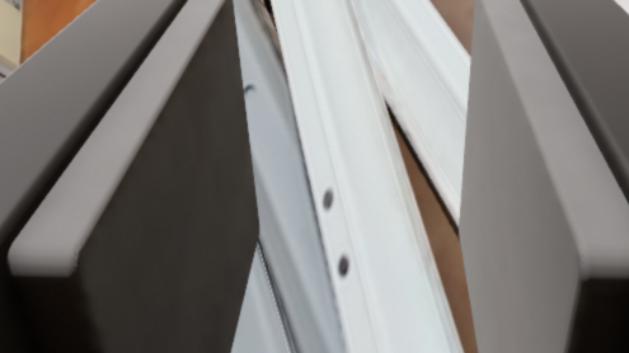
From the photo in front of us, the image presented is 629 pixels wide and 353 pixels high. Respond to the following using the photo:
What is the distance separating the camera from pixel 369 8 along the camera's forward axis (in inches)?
8.22

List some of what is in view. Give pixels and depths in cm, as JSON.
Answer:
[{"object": "white drawer slide", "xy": [367, 262], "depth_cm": 15.5}]

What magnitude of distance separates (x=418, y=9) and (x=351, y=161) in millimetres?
59

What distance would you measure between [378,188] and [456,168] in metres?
0.02

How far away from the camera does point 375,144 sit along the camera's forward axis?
175 millimetres

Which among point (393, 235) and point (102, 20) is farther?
point (393, 235)

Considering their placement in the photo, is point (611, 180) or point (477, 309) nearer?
point (611, 180)

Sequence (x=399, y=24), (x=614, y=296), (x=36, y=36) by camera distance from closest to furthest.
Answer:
(x=614, y=296)
(x=399, y=24)
(x=36, y=36)

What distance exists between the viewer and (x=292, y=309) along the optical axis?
17.1 cm

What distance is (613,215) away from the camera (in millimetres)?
29

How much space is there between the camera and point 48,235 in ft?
0.10

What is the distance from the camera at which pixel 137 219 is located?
37 millimetres

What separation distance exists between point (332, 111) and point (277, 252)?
40 millimetres

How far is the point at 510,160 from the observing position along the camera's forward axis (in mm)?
42

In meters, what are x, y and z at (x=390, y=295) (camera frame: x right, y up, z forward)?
(0.017, -0.026, 0.151)

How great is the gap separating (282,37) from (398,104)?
43 mm

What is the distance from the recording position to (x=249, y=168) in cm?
6.7

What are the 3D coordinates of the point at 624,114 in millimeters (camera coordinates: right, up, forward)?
(16, 3, 35)
